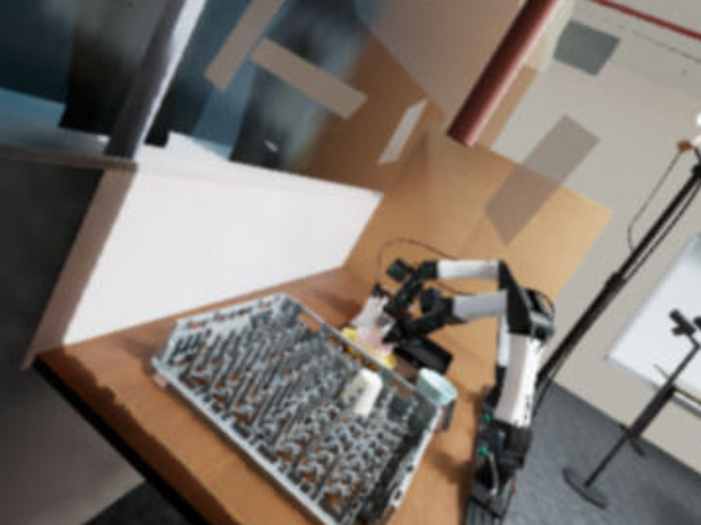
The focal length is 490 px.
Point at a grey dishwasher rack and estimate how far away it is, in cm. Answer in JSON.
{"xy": [175, 345], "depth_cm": 98.1}
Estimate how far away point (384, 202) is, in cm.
225.3
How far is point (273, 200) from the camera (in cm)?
128.6
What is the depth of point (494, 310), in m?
1.235
